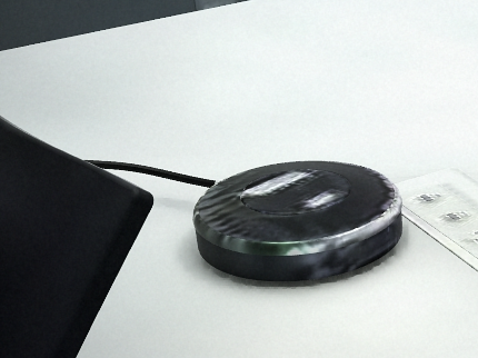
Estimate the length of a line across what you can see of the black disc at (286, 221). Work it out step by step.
Physical size: about 13.4 cm
Endpoints: (194, 227), (402, 214)
Apparent size = sqrt((402 - 194)^2 + (227 - 214)^2) = 208 px
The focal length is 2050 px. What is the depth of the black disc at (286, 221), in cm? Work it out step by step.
Depth = focal length * physical size / apparent size = 2050 * 13.4 / 208 = 132.1 cm
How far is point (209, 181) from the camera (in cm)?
140.4
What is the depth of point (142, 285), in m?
1.307
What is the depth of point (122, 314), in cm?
127.1
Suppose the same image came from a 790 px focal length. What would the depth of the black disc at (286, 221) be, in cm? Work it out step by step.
Depth = focal length * physical size / apparent size = 790 * 13.4 / 208 = 50.9 cm
